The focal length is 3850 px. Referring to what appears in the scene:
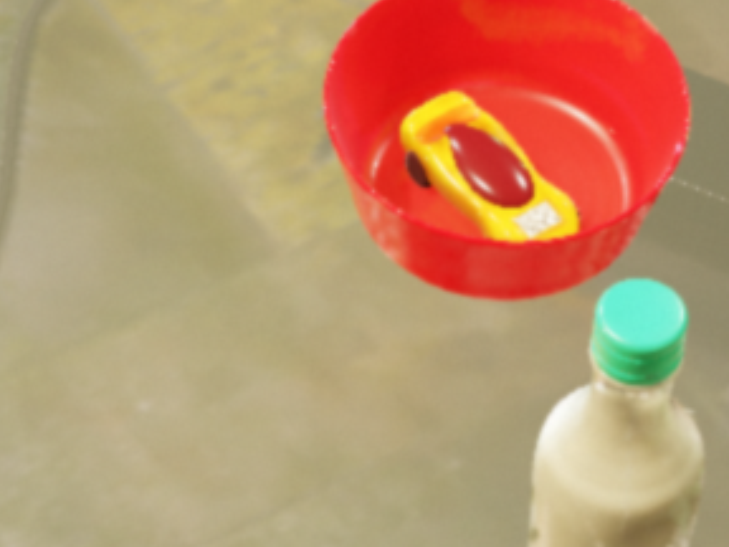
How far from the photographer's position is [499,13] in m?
1.289

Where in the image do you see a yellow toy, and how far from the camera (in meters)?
(464, 155), 1.263 meters

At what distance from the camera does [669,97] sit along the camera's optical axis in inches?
49.56

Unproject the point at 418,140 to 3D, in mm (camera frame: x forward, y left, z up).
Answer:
(1270, -18, 44)

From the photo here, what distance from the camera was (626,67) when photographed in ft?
4.196

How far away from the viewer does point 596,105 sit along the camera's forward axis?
129.6 cm

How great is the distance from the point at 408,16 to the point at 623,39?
7.2 cm

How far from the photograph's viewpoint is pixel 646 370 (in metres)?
1.044

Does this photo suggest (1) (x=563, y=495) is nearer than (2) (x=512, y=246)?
Yes

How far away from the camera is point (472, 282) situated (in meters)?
1.236

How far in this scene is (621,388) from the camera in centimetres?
105.1

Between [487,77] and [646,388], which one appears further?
[487,77]

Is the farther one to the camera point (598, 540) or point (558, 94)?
point (558, 94)

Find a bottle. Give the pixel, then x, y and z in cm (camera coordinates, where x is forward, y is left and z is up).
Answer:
(639,479), at (107.5, -7.7, -5.8)

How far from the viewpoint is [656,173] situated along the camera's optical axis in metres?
1.259

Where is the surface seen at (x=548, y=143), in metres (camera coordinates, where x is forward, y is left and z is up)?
(1.293, -0.062, 0.044)

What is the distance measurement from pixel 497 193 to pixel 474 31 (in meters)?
0.067

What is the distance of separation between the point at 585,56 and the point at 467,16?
0.042 m
